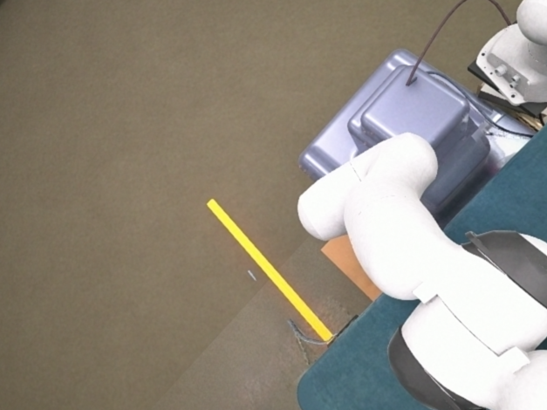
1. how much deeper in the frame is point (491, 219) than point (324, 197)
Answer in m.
0.259
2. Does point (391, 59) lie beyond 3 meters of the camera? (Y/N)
N
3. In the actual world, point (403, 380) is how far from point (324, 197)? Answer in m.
0.326
